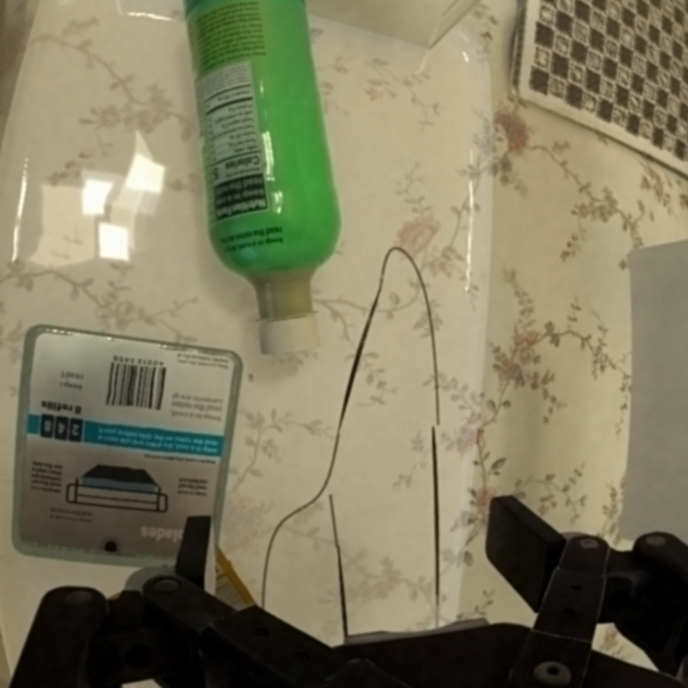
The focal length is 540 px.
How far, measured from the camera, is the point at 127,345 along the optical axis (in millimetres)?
225

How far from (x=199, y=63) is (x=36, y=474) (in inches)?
8.31

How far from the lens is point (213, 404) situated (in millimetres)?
243

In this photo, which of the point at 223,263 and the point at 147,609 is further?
the point at 223,263

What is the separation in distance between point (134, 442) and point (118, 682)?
15.2 cm

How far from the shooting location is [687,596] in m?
0.095

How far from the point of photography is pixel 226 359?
24.4 cm

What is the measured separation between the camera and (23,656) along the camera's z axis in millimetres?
70

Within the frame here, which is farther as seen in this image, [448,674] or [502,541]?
[502,541]

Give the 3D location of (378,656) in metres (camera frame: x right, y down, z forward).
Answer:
(0.008, 0.056, 0.085)

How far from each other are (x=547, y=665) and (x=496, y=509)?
8.6 cm

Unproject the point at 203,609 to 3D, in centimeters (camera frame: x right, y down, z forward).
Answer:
(-2.6, 5.2, 9.3)

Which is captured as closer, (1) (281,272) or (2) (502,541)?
(2) (502,541)

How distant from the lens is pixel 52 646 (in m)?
0.075

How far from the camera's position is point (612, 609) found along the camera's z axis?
0.112 metres

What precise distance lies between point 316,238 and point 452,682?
19.4 cm

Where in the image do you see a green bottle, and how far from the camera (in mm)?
(263, 25), 222 mm

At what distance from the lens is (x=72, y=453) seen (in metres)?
0.219
